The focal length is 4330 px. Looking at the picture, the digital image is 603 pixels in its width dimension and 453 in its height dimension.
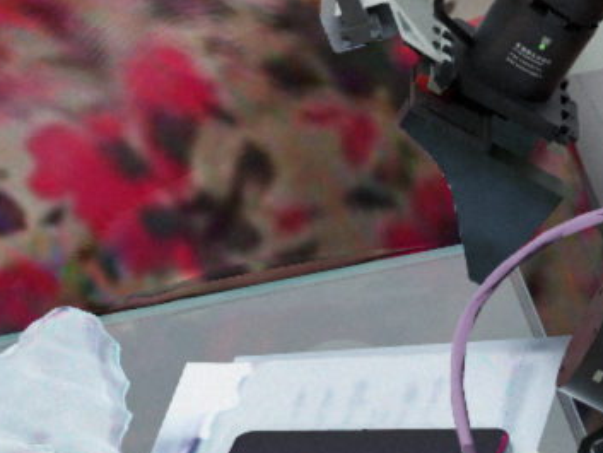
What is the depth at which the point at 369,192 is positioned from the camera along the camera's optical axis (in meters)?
3.089

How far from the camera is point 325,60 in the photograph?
3.169 m

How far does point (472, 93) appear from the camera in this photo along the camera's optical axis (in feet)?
7.890

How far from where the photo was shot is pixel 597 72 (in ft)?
13.242

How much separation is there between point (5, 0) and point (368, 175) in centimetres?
46.2

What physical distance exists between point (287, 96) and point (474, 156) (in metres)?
0.747

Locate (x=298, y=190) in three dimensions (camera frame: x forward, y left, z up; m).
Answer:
(3.090, 0.002, 0.026)

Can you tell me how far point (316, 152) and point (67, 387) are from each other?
502 mm

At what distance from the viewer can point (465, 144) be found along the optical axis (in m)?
2.383

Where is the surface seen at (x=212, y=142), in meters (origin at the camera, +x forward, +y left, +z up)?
(3.099, 0.064, 0.060)

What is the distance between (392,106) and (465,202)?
0.710 meters

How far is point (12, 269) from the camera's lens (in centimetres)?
304.9

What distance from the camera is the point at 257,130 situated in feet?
10.172

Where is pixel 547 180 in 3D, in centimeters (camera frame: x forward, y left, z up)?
(240.3, -13.7, 2.6)

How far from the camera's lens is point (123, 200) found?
3091 millimetres

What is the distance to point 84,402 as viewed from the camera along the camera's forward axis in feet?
8.651

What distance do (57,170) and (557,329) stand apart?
37.7 centimetres
